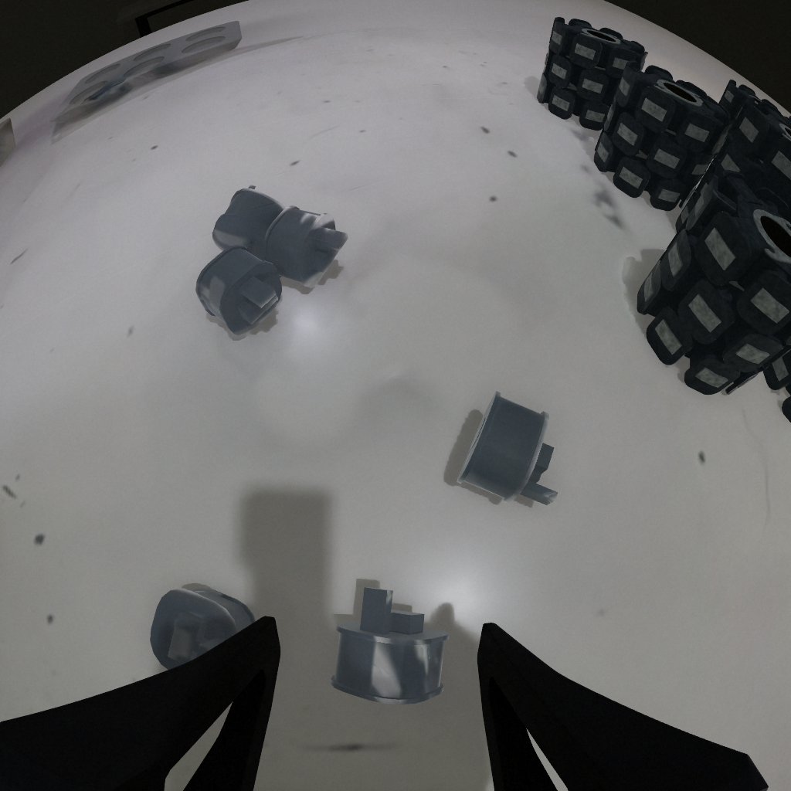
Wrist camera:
Q: How far past the fingertips, in the pointing direction, is the spot at pixel x=254, y=235? I need it in cm. Reply in plain English.
A: In the gripper's forward direction, the gap from the tips to the spot at pixel x=254, y=235 measures 10.0cm.
Q: Lining up with the spot at pixel x=751, y=120 — what's the left/right and up/down move for the gripper? I need it in cm. Reply in plain English.
A: The sideways and vertical offset from the gripper's axis to the spot at pixel x=751, y=120 is 18.7cm to the right and 19.7cm up.
Q: you're the gripper. is the spot at pixel x=674, y=344 less than 20cm from your fingertips?
A: Yes.
Q: how much do i slide the jaws over and up or down so they're lined up on the spot at pixel x=254, y=235
I need it in cm. Reply in plain English.
A: The gripper is lined up with the spot at pixel x=254, y=235 once it moves 6.0cm to the left and 12.1cm up.
Q: how far do I still have to push forward to be even with the spot at pixel x=751, y=120
I need it in cm. Reply in plain English.
A: The approach-axis offset between the TCP and the spot at pixel x=751, y=120 is 6.3cm.
